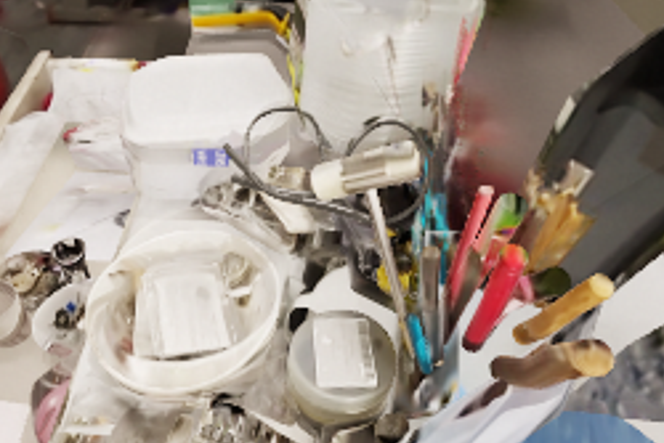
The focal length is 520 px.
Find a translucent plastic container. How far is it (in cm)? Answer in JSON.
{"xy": [354, 25], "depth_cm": 35.6}
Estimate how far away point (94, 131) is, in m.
0.715
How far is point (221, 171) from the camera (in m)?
0.392
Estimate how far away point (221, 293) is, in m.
0.319
